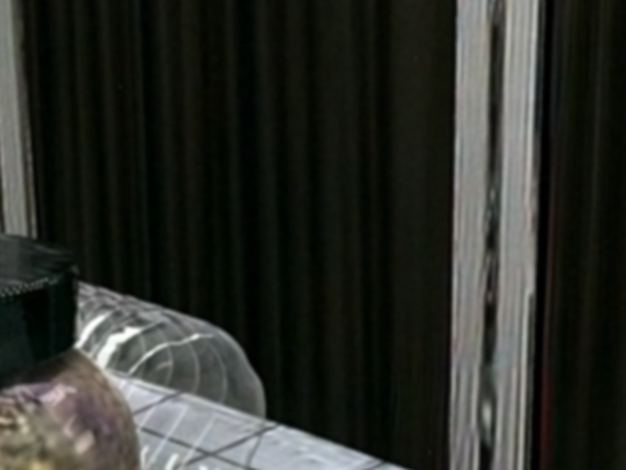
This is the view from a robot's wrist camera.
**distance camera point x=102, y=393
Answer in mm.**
374

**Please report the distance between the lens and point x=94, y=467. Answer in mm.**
360

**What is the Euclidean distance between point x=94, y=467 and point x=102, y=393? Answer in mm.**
21

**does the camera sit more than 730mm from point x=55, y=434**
Nope

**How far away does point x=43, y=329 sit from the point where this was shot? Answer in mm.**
357

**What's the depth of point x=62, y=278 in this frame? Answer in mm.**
363

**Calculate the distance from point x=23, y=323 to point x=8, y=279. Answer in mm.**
13

